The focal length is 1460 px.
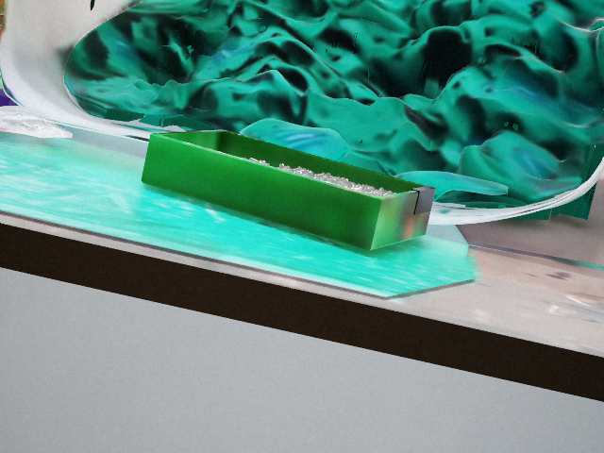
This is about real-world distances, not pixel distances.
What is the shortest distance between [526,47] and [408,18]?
10.2 cm

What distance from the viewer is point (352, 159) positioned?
3.027ft

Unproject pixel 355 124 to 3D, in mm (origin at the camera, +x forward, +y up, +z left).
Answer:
(958, 67, -35)

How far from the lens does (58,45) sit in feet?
3.179

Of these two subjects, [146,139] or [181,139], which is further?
[146,139]

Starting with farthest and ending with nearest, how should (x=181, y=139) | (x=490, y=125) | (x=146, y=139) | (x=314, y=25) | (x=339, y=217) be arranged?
(x=314, y=25), (x=490, y=125), (x=146, y=139), (x=181, y=139), (x=339, y=217)

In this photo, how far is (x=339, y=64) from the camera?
3.384ft

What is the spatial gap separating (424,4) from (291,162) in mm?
275

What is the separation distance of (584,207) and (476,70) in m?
0.119

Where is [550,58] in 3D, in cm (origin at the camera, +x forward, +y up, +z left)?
(100.5, 11.6, -17.1)

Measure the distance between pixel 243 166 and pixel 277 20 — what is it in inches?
11.80

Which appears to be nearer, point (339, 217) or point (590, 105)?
point (339, 217)

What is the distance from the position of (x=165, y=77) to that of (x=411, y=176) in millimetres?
236

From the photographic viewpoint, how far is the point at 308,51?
100.1 cm

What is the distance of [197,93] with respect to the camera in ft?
3.214

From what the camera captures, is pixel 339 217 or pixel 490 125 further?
pixel 490 125

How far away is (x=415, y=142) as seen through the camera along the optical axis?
37.12 inches

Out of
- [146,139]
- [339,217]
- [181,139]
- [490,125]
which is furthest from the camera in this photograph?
[490,125]

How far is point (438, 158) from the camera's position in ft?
3.111

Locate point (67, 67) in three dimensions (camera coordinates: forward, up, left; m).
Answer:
(0.980, 0.107, 0.158)

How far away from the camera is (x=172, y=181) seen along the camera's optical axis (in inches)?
30.07

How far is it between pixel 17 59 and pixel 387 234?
0.301 meters

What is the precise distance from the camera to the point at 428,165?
0.949m
